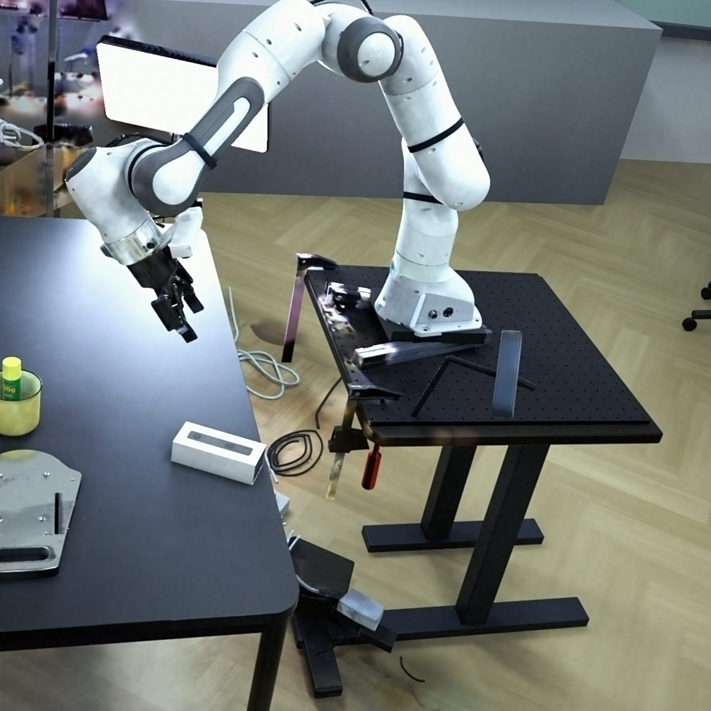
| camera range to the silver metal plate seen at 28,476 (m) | 1.66 |
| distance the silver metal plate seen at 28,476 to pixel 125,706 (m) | 0.79 |
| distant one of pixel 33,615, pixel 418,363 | pixel 418,363 |
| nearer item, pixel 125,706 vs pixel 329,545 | pixel 125,706 |
